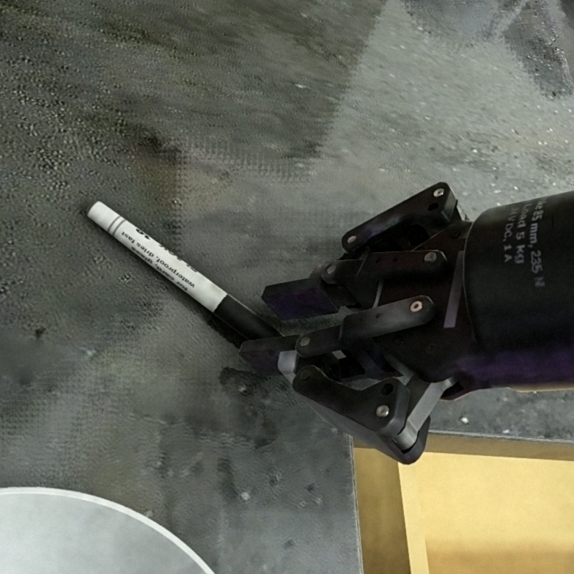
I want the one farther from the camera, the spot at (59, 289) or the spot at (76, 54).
The spot at (76, 54), I'd say.
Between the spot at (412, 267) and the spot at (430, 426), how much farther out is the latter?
84 millimetres more distance.
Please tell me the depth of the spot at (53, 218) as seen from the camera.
I'd estimate 375 millimetres.
